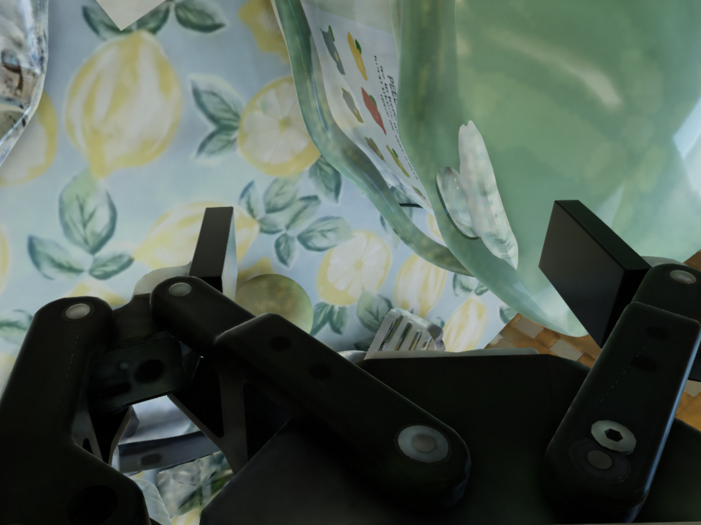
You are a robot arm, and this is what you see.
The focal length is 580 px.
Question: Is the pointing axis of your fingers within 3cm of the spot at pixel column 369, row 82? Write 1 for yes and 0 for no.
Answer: 1

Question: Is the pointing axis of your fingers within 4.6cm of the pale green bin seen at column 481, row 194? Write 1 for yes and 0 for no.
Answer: 0

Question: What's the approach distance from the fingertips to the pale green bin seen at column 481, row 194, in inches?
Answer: That'd be 2.8in.

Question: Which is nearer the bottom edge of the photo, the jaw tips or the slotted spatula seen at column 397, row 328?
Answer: The slotted spatula seen at column 397, row 328 is nearer the bottom of the photo than the jaw tips.

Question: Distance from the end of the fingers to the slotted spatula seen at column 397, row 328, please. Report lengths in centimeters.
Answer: I estimate 38.3cm.

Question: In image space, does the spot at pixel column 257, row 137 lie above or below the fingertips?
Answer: The spot at pixel column 257, row 137 appears above the fingertips in the photo.

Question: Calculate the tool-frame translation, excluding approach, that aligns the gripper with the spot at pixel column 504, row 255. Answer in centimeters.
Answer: Go 7.3cm right and 6.1cm down.

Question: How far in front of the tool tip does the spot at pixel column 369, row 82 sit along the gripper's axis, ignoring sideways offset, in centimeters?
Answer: 15.0cm from the fingertips.

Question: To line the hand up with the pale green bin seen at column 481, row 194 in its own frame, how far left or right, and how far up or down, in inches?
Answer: You'd move 2.1in right and 1.0in down.

